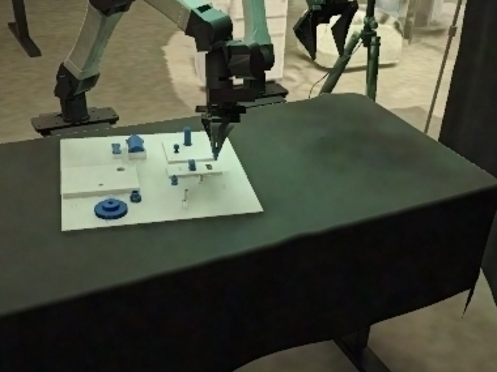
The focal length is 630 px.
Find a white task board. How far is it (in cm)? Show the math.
Location: (161, 199)
Edge pixels: (61, 186), (243, 169)
Size in the image = sqrt((243 - 61)^2 + (186 - 169)^2) = 183 px
True size ≈ 38.1 cm
Distance from the camera = focal length * true size / size in the image = 630 * 38.1 / 183 = 131.2 cm
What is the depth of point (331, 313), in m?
1.37
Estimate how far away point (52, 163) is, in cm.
137.4
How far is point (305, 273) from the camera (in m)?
1.27
